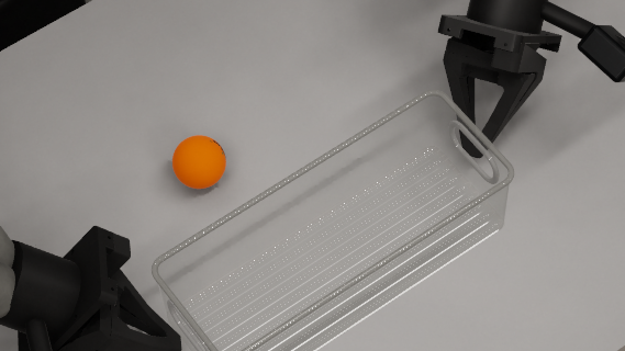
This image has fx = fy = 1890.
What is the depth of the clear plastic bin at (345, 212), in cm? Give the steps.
Real size ≈ 11.7 cm
Edge pixels: (293, 172), (382, 306)
Apparent size = √((382 - 293)² + (306 - 172)²) = 161 px
Distance from the camera = focal length · real size / apparent size = 1890 · 11.7 / 161 = 137.3 cm
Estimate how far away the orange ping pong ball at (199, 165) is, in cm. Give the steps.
Real size ≈ 4.0 cm
Edge pixels: (199, 135), (199, 188)
Apparent size = 188 - 135 = 53 px
Distance from the camera = focal length · real size / apparent size = 1890 · 4.0 / 53 = 142.6 cm
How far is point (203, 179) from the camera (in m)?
1.41
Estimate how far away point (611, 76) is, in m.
1.36
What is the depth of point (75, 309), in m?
1.26
